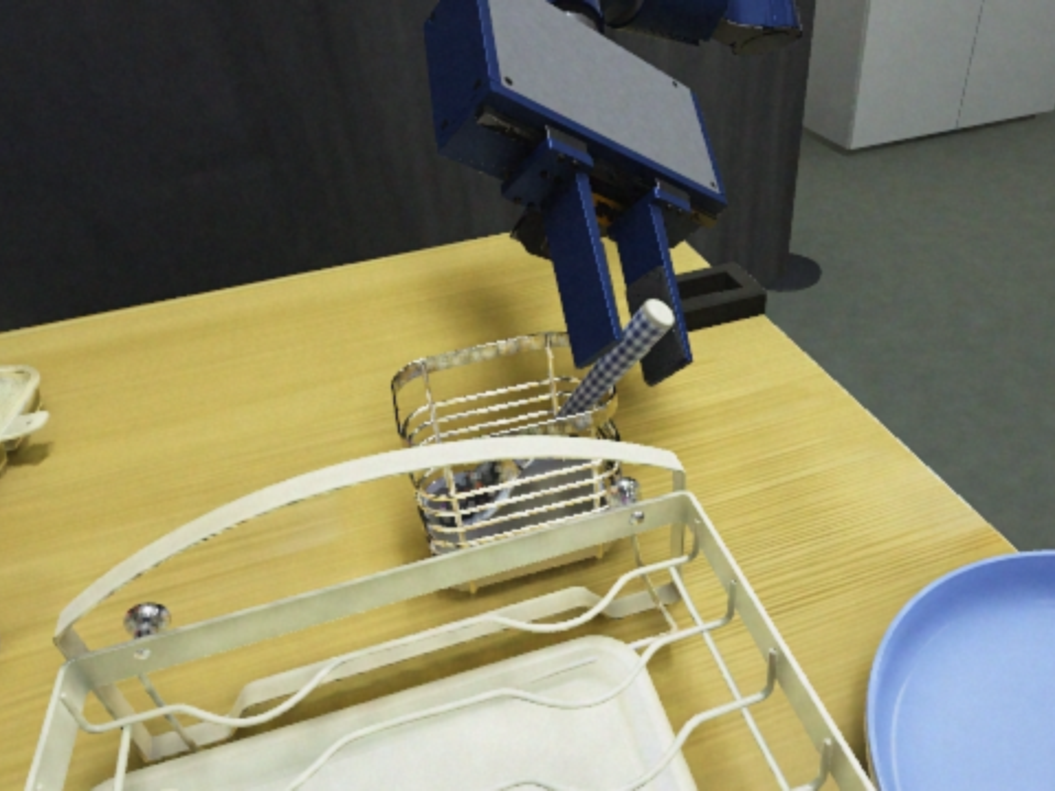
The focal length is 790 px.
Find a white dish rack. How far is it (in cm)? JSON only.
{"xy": [251, 625], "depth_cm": 30.7}
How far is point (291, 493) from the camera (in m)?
0.277
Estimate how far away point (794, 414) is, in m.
0.511
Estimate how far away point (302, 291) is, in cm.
69.3
